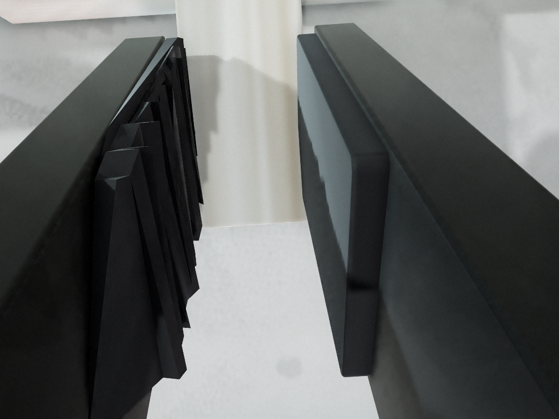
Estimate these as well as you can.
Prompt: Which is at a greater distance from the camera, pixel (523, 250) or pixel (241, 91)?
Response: pixel (241, 91)

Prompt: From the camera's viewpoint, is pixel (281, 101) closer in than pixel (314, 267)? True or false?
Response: true

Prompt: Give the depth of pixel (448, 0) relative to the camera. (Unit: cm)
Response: 13.9

